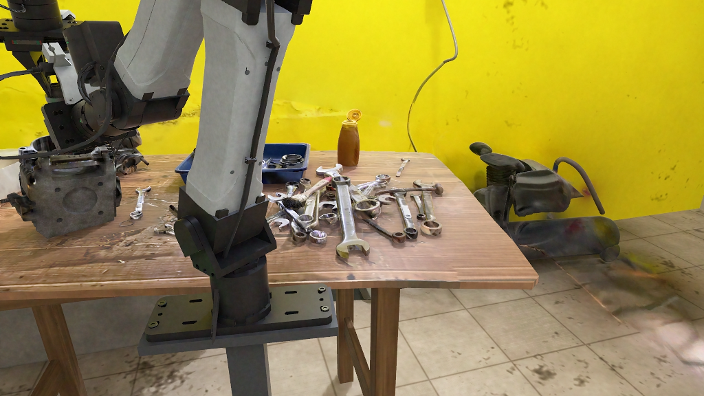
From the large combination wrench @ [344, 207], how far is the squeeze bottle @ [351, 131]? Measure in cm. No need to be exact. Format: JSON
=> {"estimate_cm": 31}
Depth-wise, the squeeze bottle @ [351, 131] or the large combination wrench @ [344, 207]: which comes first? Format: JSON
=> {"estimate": "large combination wrench"}
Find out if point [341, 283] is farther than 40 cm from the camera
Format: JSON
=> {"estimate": true}
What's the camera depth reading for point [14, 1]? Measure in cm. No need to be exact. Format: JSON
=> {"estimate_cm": 56}
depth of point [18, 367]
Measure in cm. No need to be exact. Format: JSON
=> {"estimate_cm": 143}
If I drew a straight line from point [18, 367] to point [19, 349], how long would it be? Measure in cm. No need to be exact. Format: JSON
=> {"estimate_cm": 7}
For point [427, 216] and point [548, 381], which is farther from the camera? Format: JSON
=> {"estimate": "point [548, 381]"}
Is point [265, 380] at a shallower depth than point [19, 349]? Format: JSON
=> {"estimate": true}
